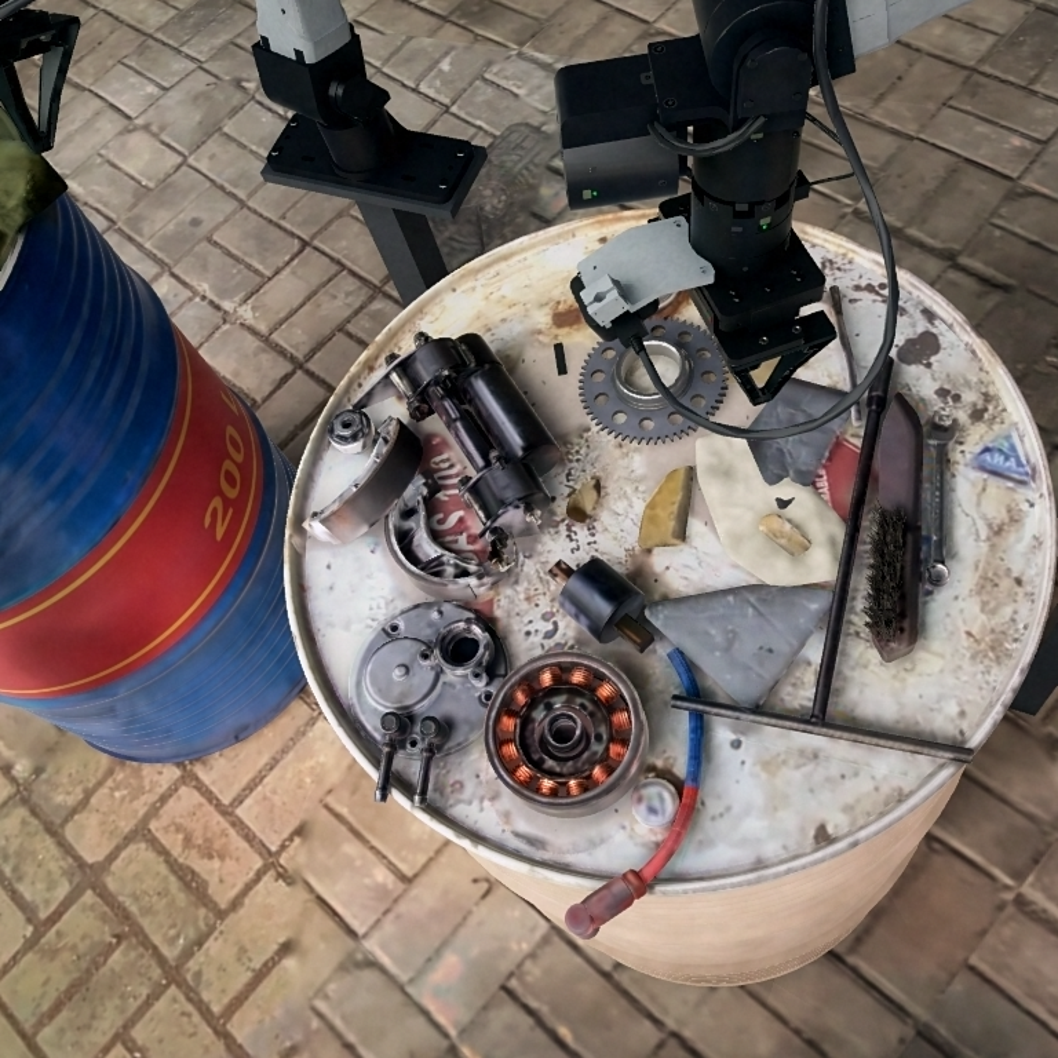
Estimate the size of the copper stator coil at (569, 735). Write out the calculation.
True span ≈ 11.2 cm
Opposite edges: (508, 674), (626, 792)
Span in the image = √((626 - 508)² + (792 - 674)²) = 167 px
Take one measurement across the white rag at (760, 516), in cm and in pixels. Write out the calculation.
True span ≈ 7.6 cm
Opposite edges: (732, 559), (788, 476)
Span in the image = √((788 - 732)² + (559 - 476)²) = 100 px
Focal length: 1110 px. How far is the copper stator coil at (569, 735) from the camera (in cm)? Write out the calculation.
Distance = focal length · true span / span in the image = 1110 · 11.2 / 167 = 74.4 cm
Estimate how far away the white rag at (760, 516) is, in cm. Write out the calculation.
Distance = focal length · true span / span in the image = 1110 · 7.6 / 100 = 84.4 cm
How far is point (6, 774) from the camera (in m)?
1.818
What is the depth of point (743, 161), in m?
0.569
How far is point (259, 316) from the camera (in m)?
2.195
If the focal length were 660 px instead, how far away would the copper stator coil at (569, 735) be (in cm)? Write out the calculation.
Distance = focal length · true span / span in the image = 660 · 11.2 / 167 = 44.3 cm
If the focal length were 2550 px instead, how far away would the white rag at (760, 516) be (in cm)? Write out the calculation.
Distance = focal length · true span / span in the image = 2550 · 7.6 / 100 = 193.8 cm
